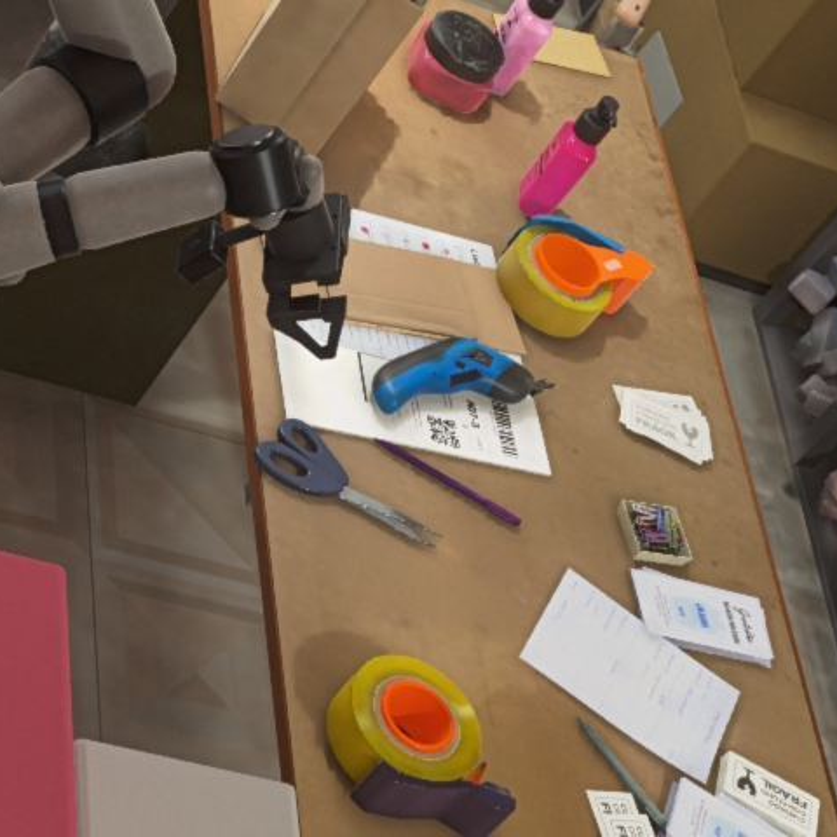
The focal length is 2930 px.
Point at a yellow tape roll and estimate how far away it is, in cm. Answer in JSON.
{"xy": [387, 761], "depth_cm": 247.7}
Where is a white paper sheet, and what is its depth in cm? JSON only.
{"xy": [583, 639], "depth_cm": 275.9}
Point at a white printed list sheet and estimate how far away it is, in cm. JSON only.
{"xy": [438, 246], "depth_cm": 303.2}
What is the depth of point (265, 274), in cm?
247.3
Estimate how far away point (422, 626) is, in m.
2.671
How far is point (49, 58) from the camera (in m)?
2.465
